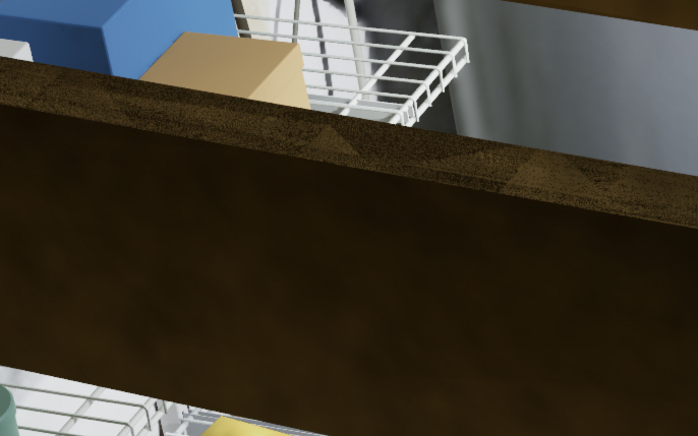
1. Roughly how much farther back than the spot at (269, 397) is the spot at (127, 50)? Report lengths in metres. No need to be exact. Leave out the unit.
1.7
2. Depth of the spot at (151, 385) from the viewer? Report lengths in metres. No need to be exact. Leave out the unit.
2.4
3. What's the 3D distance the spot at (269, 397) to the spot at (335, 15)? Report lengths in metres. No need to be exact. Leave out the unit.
2.4
